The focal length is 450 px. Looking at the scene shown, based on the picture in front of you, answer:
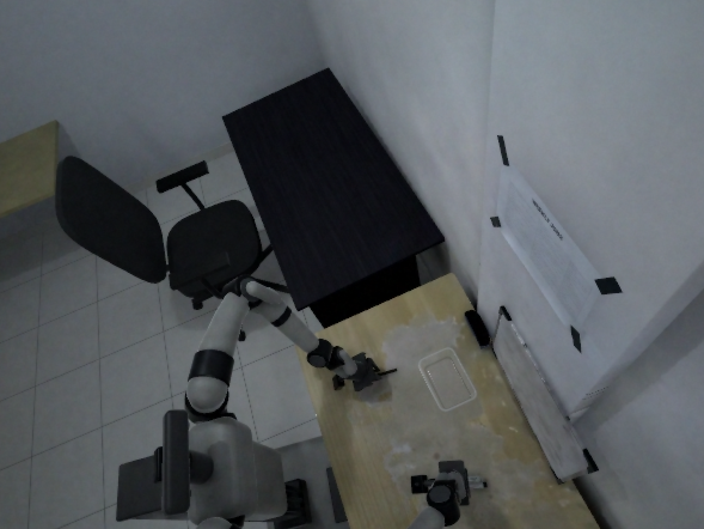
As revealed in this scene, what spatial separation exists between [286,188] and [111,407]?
5.131ft

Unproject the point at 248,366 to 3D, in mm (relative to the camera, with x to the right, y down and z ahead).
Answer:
(-547, 536, 2371)

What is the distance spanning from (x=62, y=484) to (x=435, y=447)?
6.641 ft

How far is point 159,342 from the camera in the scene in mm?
2555

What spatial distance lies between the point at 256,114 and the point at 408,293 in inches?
49.36

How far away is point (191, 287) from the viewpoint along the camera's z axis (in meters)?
2.100

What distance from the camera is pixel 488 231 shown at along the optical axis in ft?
3.413

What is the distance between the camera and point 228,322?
1.029 m

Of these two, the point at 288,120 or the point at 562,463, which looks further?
the point at 288,120

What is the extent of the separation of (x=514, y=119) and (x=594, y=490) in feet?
3.447

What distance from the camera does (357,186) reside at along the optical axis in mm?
1849

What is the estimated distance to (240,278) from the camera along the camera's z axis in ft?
3.657

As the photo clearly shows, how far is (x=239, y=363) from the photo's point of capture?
2.391 metres

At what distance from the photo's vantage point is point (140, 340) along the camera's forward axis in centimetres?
258.9

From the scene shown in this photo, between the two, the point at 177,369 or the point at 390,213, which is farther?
the point at 177,369

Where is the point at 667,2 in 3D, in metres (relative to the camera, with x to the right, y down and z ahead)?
(0.256, -0.212, 0.365)

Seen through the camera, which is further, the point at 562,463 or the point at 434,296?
the point at 434,296
